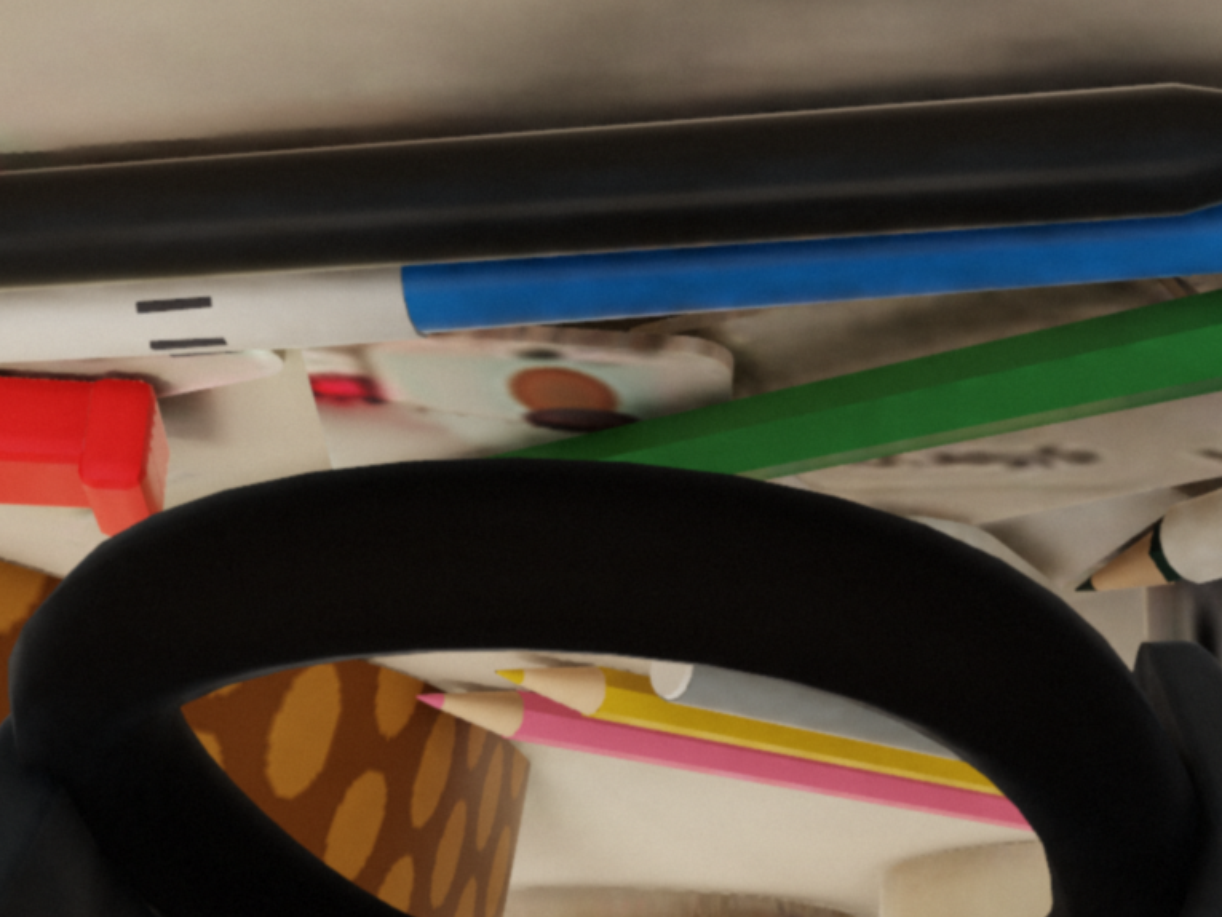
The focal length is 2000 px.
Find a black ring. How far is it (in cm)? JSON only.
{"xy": [754, 542], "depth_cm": 7.5}
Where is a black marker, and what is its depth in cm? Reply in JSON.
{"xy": [973, 152], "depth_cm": 13.4}
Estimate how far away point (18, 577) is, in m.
0.25
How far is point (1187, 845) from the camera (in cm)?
9.2
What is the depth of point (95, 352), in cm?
15.5
